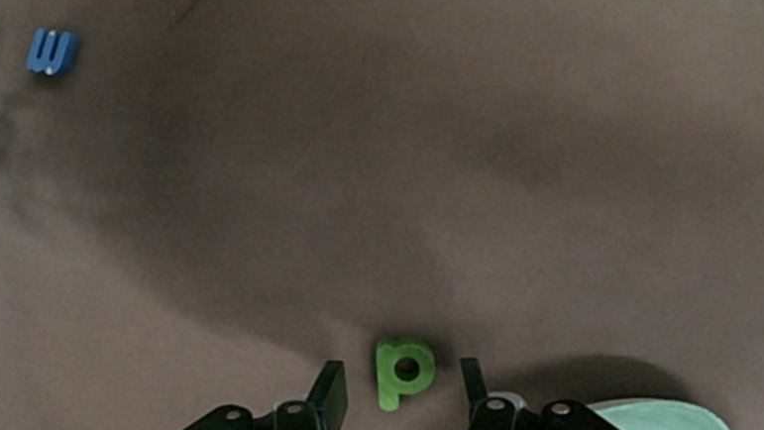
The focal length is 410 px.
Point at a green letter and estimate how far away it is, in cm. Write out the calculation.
Location: (390, 351)
Opposite edges: (377, 375), (434, 371)
Size in the image = √((434 - 377)² + (375 - 371)²) = 57 px
Physical size ≈ 2.4 cm
Distance from the camera = focal length · physical size / size in the image = 410 · 2.4 / 57 = 17.3 cm
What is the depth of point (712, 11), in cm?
14.7
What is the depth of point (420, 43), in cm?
15.4
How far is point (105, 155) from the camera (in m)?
0.161
